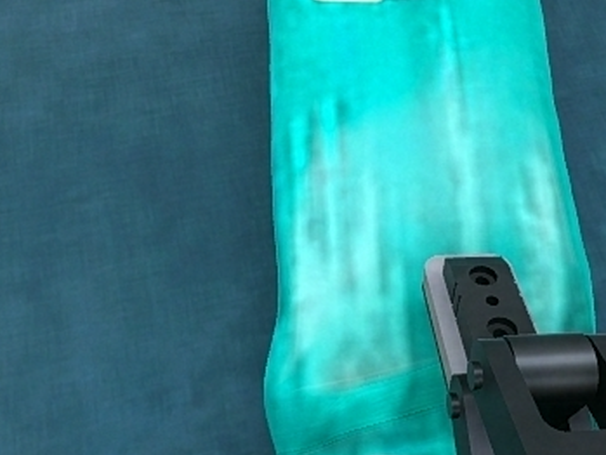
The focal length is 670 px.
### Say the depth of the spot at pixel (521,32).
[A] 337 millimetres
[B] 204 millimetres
B

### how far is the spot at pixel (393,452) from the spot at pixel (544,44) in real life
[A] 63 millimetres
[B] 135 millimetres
B

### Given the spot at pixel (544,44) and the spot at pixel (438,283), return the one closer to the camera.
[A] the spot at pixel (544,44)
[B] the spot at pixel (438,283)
B

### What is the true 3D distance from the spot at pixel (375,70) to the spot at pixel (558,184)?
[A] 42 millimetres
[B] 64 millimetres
B

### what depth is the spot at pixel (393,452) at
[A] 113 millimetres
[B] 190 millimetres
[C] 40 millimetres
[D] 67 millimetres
B

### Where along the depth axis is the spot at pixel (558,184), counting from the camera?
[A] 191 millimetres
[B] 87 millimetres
A

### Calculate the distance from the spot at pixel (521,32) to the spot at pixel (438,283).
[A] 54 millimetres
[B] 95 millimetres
B

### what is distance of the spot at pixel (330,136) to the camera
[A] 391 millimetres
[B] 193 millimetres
B

